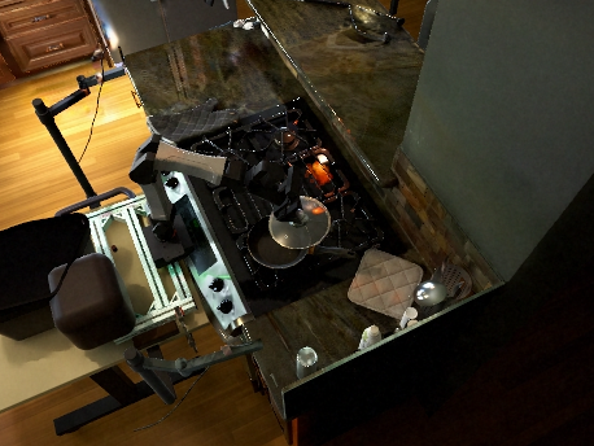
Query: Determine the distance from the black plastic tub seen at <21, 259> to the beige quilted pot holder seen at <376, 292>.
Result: It comes to 109 cm.
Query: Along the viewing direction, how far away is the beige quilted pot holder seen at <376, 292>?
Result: Somewhere near 164 cm.
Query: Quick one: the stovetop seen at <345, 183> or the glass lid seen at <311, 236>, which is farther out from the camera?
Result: It's the stovetop.
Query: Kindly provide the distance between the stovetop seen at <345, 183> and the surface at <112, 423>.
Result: Around 151 cm.
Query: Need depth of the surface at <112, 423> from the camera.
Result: The surface at <112, 423> sits about 231 cm away.
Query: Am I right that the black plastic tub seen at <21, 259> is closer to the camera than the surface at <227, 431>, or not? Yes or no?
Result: Yes.
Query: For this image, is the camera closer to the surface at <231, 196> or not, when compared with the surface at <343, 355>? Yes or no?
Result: No.
